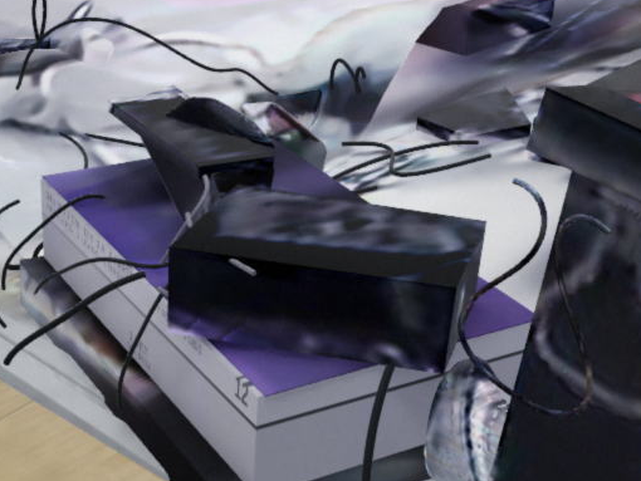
Input: Say the depth of the black box at (405, 270).
Output: 57.6 centimeters from the camera.
Input: What's the length of the vector from pixel (608, 128) to the black box at (405, 270)?
Output: I'd say 13.7 centimeters.
Input: Guess how far pixel (608, 128) is from the lens.
Output: Around 47.4 centimeters.
Input: Would you say pixel (621, 460) sits under 20 centimeters away from the camera?
Output: no
Input: Guess how far pixel (377, 281) is from the lens.
Output: 56.9 centimeters or so.
Input: For this image, determine the depth of pixel (135, 391).
Output: The camera is 65.0 centimeters from pixel (135, 391).
